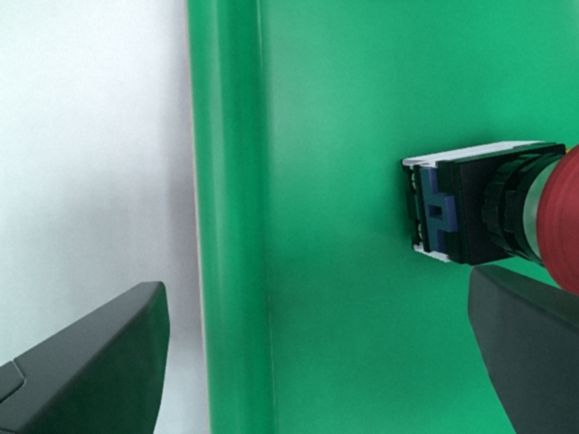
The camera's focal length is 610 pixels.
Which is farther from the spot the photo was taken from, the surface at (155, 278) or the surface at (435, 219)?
The surface at (155, 278)

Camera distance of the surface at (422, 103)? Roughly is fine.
8 in

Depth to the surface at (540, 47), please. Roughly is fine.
8 in

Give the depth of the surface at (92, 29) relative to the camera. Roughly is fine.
8 in

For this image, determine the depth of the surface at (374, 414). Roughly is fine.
8 in

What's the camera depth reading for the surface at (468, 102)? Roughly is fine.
8 in

